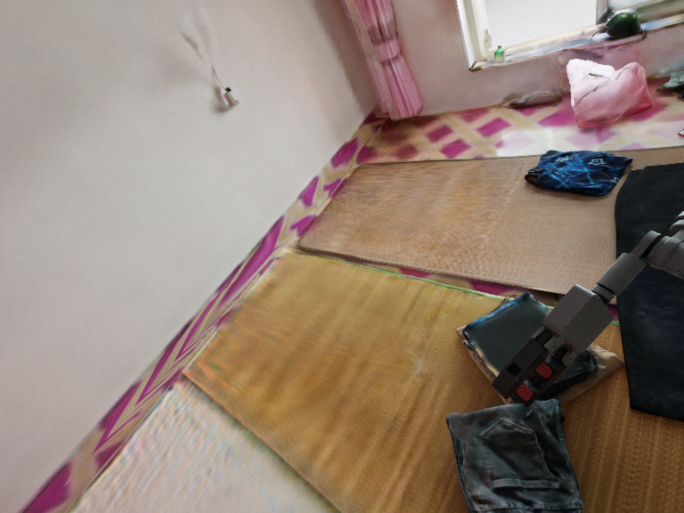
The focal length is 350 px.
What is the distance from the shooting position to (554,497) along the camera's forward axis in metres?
0.783

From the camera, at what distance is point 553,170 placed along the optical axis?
4.912 ft

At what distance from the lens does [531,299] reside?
1.124 m

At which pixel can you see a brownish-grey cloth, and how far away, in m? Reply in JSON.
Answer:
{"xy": [526, 104], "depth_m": 1.958}

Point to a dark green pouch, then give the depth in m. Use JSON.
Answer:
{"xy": [618, 24], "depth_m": 1.584}

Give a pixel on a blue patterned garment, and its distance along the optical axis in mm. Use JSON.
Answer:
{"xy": [601, 177], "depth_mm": 1370}

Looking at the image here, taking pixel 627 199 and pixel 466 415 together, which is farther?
pixel 627 199

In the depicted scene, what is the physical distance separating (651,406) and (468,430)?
430 millimetres

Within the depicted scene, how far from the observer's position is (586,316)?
76.7 centimetres

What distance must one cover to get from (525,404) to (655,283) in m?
0.581

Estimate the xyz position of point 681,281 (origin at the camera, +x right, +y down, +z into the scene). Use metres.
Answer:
(0.979, 0.073, 1.012)

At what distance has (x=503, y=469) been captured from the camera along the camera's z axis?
84.7 centimetres

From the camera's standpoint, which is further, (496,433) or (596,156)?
(596,156)

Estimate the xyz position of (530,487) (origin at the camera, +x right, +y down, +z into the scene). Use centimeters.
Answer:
(43.7, 53.6, 81.4)

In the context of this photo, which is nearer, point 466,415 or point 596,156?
point 466,415

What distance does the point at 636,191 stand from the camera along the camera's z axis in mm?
1281

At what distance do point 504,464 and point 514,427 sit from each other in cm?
9.0

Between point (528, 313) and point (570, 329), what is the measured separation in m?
0.335

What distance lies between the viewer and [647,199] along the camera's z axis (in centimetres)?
123.6

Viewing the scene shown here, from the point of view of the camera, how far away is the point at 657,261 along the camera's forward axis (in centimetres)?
74.4

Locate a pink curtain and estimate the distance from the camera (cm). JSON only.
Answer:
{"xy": [392, 58], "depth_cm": 212.5}
